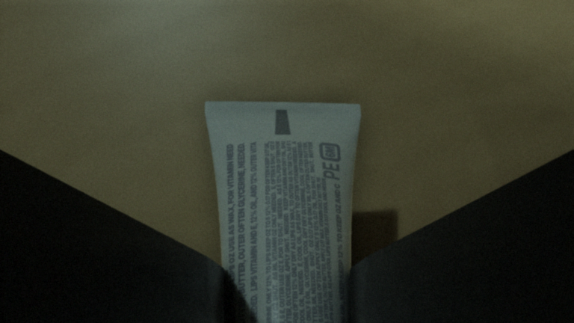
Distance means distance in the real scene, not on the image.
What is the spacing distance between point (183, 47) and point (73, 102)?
0.026m

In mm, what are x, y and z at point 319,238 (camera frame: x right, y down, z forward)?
(4, 10, 81)

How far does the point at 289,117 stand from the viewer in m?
0.094

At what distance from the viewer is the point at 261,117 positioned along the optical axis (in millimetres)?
94

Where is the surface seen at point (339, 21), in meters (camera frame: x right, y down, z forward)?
(0.011, -0.030, 0.128)

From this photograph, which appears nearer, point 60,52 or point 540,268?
point 540,268

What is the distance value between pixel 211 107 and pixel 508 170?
0.062 meters

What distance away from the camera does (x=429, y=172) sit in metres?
0.120

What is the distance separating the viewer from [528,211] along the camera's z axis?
0.085ft

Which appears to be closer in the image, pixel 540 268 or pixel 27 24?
pixel 540 268

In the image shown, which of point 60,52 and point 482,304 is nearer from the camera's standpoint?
point 482,304

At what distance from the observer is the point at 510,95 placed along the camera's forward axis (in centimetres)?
12.2

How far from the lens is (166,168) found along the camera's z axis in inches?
4.87

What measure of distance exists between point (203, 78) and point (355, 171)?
0.123 feet

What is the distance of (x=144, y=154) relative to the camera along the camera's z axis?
125 millimetres

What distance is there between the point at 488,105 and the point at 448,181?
0.018 m

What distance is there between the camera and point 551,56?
12.3cm
